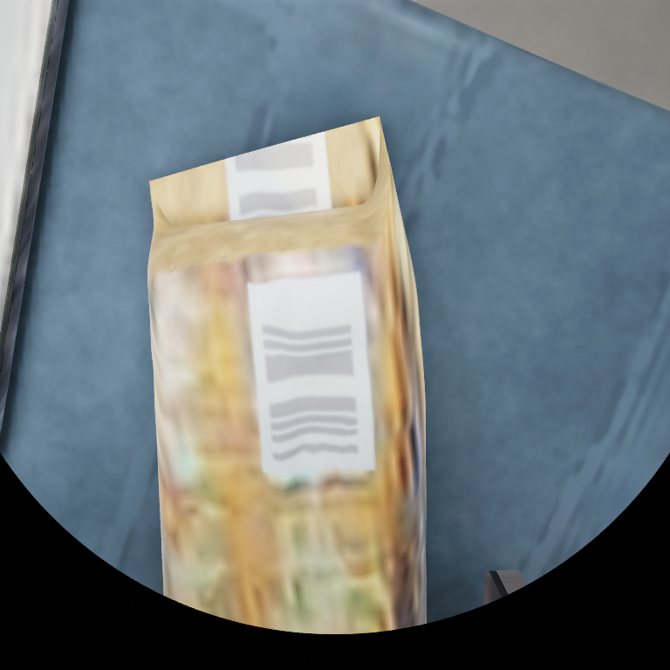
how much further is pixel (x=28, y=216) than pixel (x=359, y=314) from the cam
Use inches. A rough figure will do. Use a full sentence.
How much farther pixel (x=28, y=216) is than pixel (x=359, y=314) from the camera: 1 in.

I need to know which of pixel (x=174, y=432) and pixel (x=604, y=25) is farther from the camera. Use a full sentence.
Comparing how far pixel (x=174, y=432) and pixel (x=604, y=25) are from the camera, the farther is pixel (x=604, y=25).

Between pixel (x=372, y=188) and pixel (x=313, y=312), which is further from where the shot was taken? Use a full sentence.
Of pixel (x=313, y=312) and pixel (x=372, y=188), the one farther from the camera is pixel (x=372, y=188).

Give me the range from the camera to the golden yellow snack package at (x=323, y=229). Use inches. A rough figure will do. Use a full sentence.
The depth at the golden yellow snack package at (x=323, y=229) is 6 in.

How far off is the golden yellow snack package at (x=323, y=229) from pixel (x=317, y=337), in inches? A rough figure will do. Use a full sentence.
Measured point to point, pixel (x=317, y=337) and the golden yellow snack package at (x=323, y=229) are 1 in apart.

